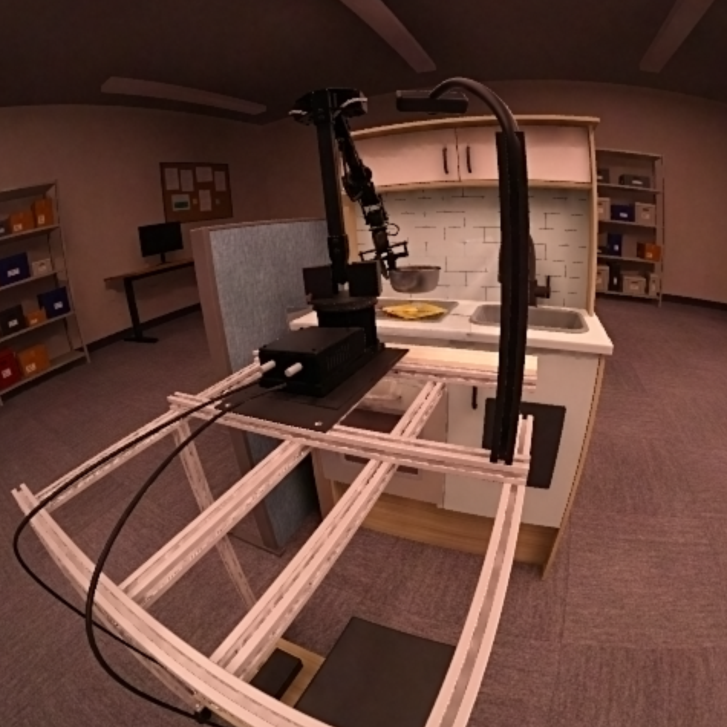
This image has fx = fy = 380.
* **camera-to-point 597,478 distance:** 113.0 cm
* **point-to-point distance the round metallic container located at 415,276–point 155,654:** 71.1 cm
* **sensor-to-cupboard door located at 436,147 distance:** 75.7 cm
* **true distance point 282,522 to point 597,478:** 107.7 cm
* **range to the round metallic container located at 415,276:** 73.2 cm
